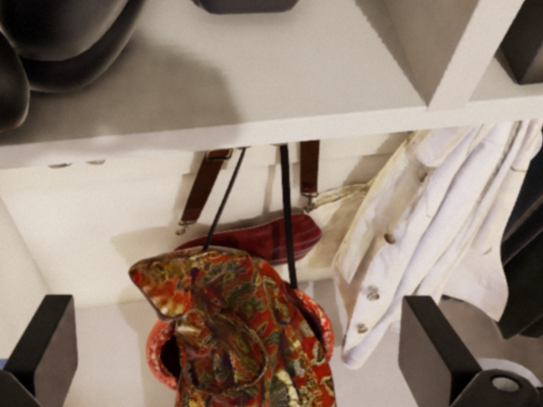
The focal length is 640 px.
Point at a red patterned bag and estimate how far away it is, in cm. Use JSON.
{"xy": [300, 300], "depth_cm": 96.0}
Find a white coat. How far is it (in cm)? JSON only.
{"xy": [466, 207], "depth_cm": 75.8}
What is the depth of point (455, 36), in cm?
25.7
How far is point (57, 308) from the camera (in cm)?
15.6
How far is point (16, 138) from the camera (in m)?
0.275
